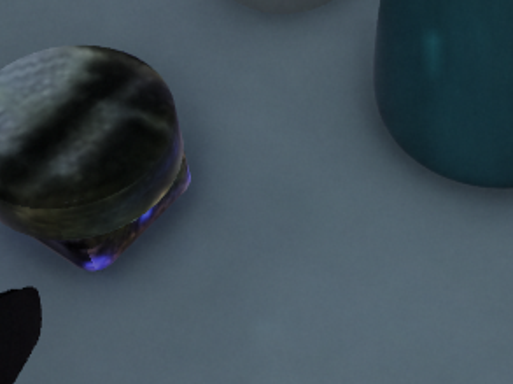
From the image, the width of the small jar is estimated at 62 millimetres.
